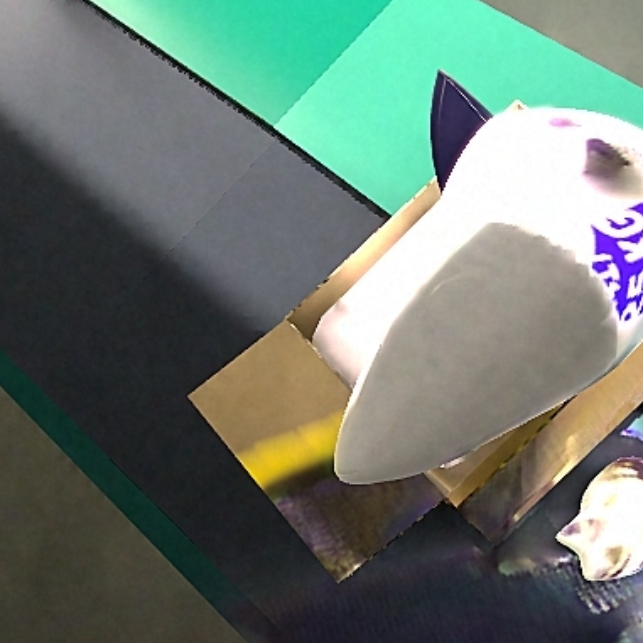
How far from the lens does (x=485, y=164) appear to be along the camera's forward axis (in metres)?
1.012

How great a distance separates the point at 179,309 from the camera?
1.397 meters

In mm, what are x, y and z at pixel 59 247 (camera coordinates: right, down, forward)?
(-310, -88, 1489)

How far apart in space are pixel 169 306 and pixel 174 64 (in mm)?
337

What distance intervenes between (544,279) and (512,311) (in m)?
0.032

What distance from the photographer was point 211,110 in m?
1.506

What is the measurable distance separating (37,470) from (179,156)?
90.8 cm

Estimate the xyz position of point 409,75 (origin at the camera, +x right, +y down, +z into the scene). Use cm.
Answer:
(9.8, -27.5, 141.2)

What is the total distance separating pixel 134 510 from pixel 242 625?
0.578 ft

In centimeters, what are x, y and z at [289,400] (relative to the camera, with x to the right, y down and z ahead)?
(-2.9, 7.0, 112.0)

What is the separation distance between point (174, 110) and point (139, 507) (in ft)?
1.631

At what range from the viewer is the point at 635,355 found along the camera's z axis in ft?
3.550

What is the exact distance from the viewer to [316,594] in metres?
1.208

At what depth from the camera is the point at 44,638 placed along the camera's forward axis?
81.22 inches

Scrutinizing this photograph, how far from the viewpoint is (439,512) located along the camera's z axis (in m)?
1.205

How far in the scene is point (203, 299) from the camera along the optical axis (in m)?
1.393

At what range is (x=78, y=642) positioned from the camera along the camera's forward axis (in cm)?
204.2

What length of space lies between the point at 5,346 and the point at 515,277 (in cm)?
75.2
